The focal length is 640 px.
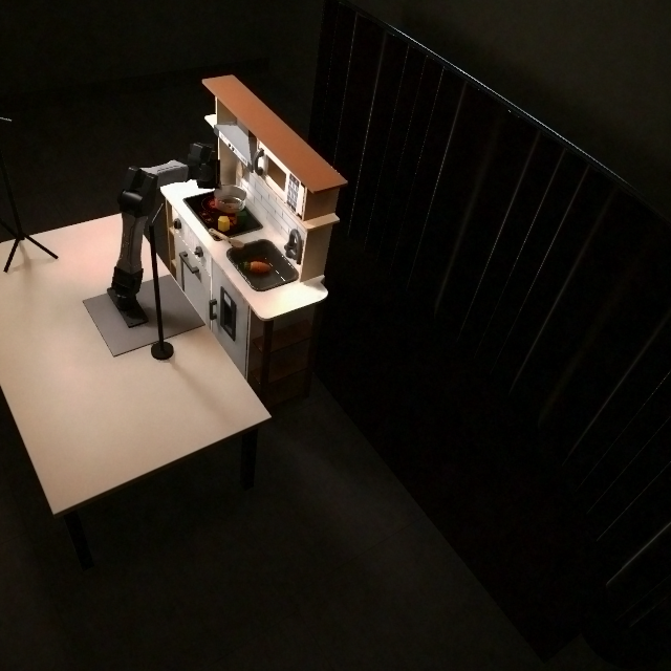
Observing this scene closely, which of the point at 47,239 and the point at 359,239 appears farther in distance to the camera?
the point at 359,239

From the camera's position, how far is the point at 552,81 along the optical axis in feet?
8.62

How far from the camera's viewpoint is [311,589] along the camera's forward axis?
79.36 inches

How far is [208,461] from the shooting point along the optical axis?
2.28m

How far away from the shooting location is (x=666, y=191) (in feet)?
7.82

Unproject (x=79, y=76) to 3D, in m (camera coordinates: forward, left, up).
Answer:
(3.755, 1.496, 1.515)

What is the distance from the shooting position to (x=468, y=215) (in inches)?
100.95

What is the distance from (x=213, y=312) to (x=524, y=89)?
1.63 metres

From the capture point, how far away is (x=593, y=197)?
2066 millimetres

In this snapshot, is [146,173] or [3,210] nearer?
[146,173]

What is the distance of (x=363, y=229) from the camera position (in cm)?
321.8

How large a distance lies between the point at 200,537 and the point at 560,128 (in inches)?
83.59

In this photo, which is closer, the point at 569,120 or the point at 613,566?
the point at 613,566

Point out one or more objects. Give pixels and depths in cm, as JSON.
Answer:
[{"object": "pot", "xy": [231, 196], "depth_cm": 243.5}, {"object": "microwave door", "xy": [295, 200], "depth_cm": 195.8}]

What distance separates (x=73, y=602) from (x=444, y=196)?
1961 millimetres

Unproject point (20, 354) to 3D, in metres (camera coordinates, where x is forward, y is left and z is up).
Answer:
(1.958, 0.959, -0.059)

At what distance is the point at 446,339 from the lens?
2.86 meters

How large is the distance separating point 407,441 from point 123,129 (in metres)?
2.52
